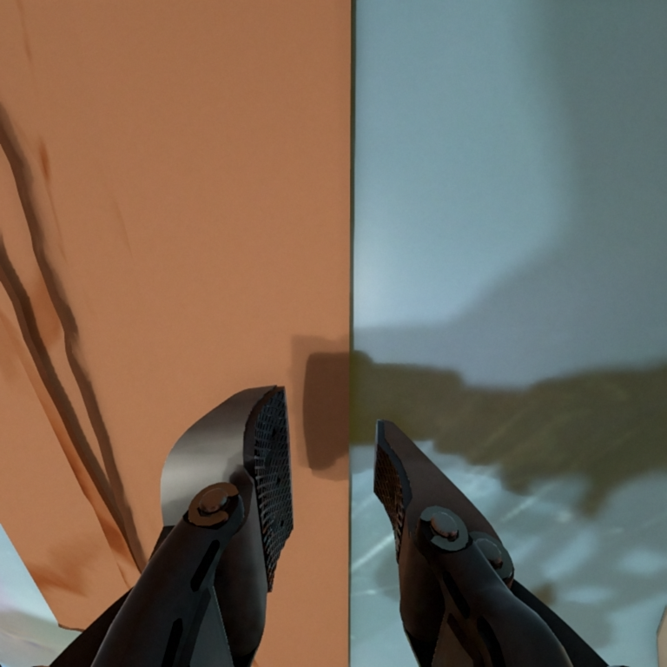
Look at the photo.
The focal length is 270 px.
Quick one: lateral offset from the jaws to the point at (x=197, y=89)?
4.0 centimetres left

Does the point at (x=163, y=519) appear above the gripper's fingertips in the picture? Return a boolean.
False

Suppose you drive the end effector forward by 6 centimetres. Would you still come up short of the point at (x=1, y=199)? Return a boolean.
False

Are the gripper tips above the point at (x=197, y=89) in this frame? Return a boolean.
False

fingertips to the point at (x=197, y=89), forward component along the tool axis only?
0.9 centimetres

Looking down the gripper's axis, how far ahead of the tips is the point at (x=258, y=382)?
0.8 centimetres

